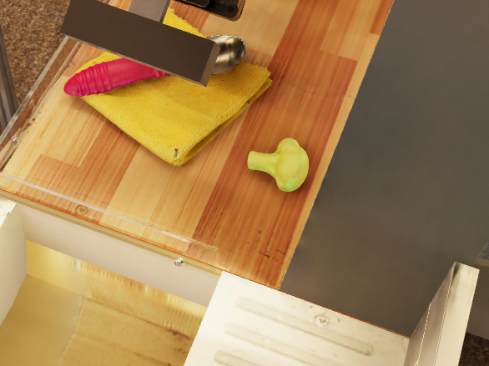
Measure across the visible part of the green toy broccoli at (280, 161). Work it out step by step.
True size: about 2.8 cm
Endpoints: (271, 175), (295, 140)
Size in pixels = sqrt((295 - 271)^2 + (175 - 140)^2) = 42 px
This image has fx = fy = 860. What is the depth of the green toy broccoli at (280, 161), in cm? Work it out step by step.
Depth = focal length * true size / size in pixels = 860 * 2.8 / 42 = 57.3 cm
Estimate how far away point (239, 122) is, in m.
0.60
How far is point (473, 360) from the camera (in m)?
1.05
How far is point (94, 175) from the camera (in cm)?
57.1
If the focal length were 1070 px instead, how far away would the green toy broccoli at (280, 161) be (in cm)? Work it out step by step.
Depth = focal length * true size / size in pixels = 1070 * 2.8 / 42 = 71.3 cm
